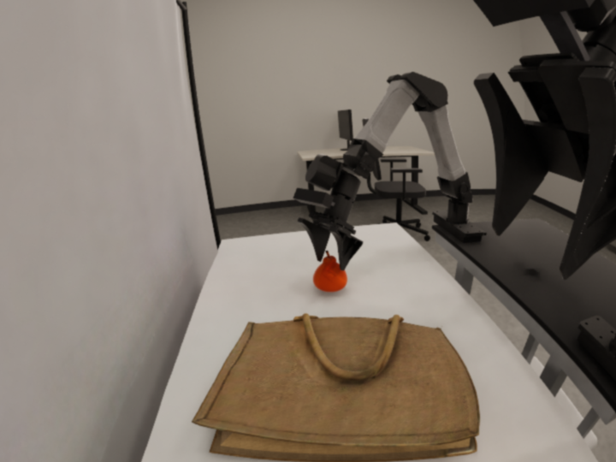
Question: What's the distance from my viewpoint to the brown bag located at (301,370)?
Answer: ~44.9 cm

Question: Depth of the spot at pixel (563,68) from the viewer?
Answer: ~12.5 cm

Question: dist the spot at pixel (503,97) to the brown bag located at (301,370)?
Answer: ~43.3 cm

